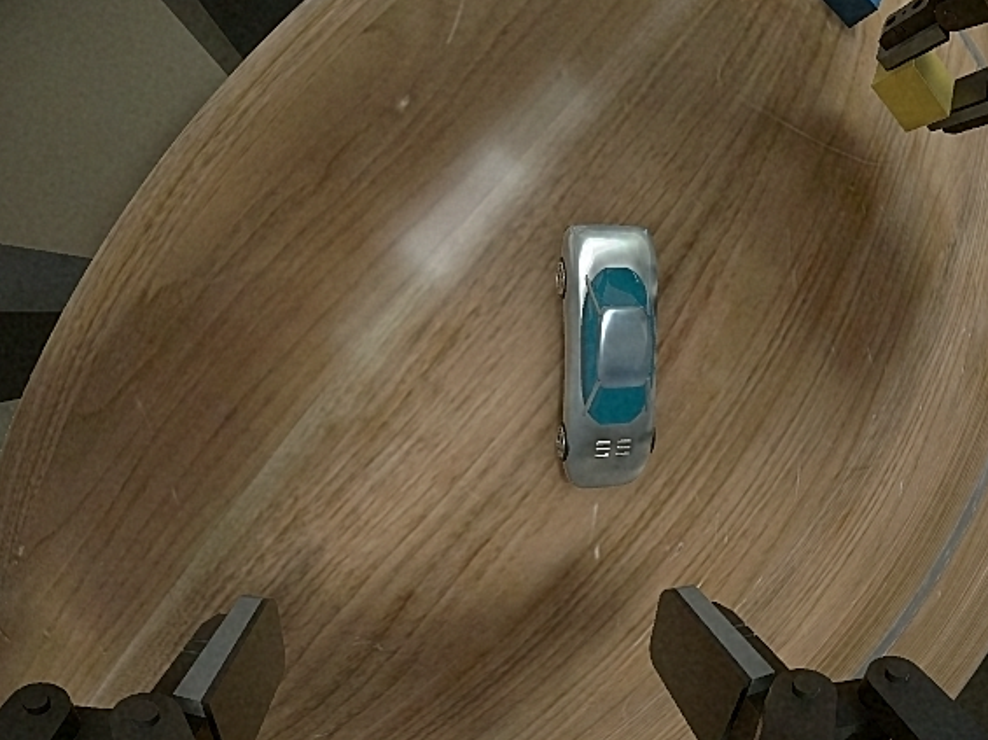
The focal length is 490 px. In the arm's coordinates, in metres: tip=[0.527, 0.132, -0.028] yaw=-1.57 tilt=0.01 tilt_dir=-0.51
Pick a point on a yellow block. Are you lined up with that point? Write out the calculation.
Yellow block: pixel (920, 100)
Where the gripper would land: (458, 515)
Error right in the picture ≈ 0.176 m
Error up in the picture ≈ 0.155 m
Picture right, in the arm's axes = (cos(yaw), sin(yaw)) = (cos(-1.57), sin(-1.57)) = (0.001, -1.000)
Picture up, in the arm's axes = (-sin(yaw), cos(yaw)) = (1.000, 0.001)
Move = error right · picture right + error up · picture up = 0.176 · (0.001, -1.000) + 0.155 · (1.000, 0.001) = (0.155, -0.176) m
Target = tip + move = (0.527, 0.132) + (0.155, -0.176) = (0.682, -0.044) m
Distance to move = √(0.155² + (-0.176)²) = 0.235 m
Lined up (within 0.02 m)? 0.235 ≥ 0.02, so no
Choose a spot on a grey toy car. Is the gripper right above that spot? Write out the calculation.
Grey toy car: pixel (609, 380)
Where the gripper would land: (458, 515)
Error right in the picture ≈ 0.045 m
Error up in the picture ≈ 0.051 m
Picture right, in the arm's axes = (cos(yaw), sin(yaw)) = (cos(-1.57), sin(-1.57)) = (0.001, -1.000)
Picture up, in the arm's axes = (-sin(yaw), cos(yaw)) = (1.000, 0.001)
Move = error right · picture right + error up · picture up = 0.045 · (0.001, -1.000) + 0.051 · (1.000, 0.001) = (0.051, -0.045) m
Target = tip + move = (0.527, 0.132) + (0.051, -0.045) = (0.578, 0.087) m
Distance to move = √(0.051² + (-0.045)²) = 0.068 m
Lined up (within 0.02 m)? 0.068 ≥ 0.02, so no
